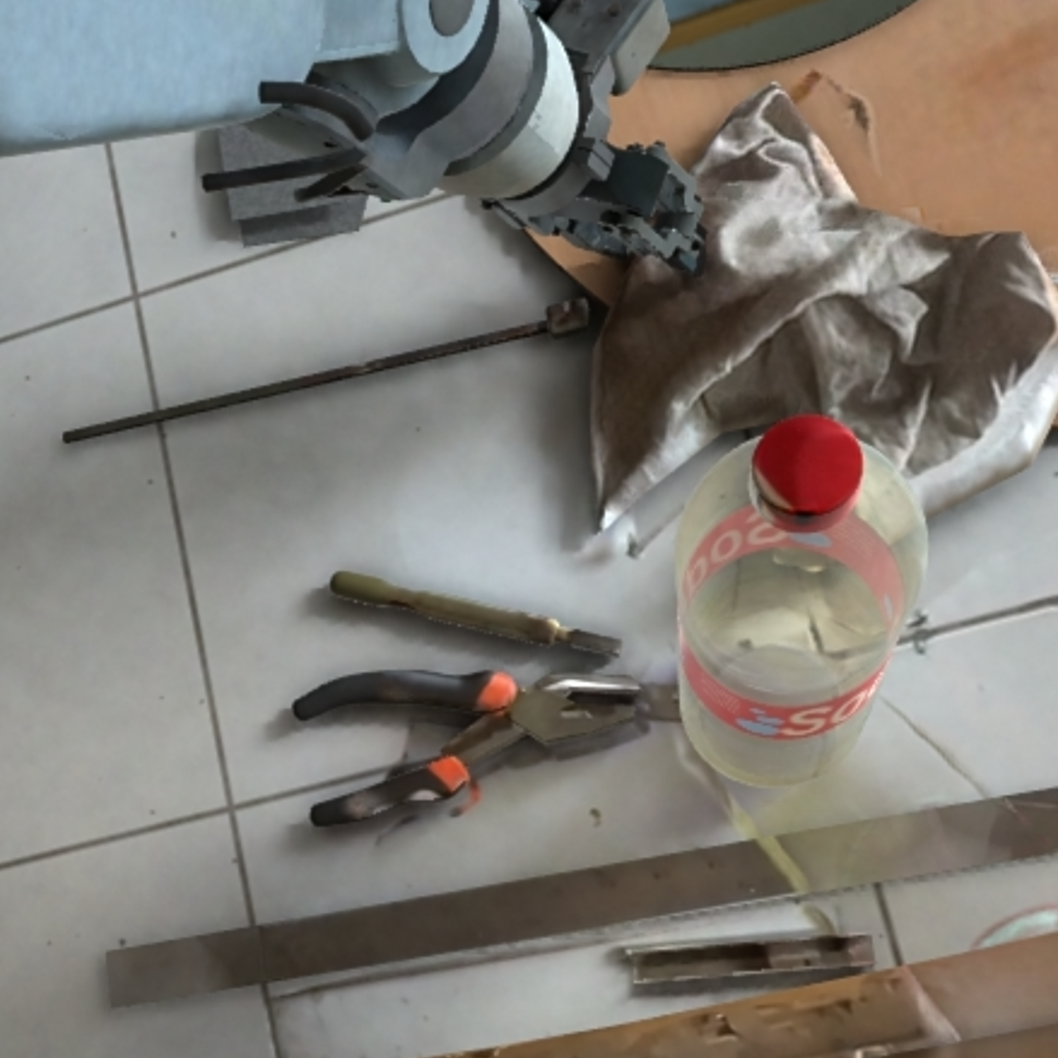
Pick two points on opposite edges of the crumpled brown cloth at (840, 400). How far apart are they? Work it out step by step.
Physical size ≈ 20.6 cm
Endpoints: (627, 270), (985, 489)
Size in the image = √((985 − 627)² + (489 − 270)²) = 420 px
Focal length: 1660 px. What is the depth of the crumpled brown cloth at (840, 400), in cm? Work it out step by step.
Distance from the camera = focal length × physical size / size in the image = 1660 × 20.6 / 420 = 81.4 cm
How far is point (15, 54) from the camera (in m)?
0.443
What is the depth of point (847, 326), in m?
0.803
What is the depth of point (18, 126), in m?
0.454
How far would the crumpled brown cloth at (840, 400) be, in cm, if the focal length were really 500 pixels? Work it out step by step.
Distance from the camera = focal length × physical size / size in the image = 500 × 20.6 / 420 = 24.5 cm
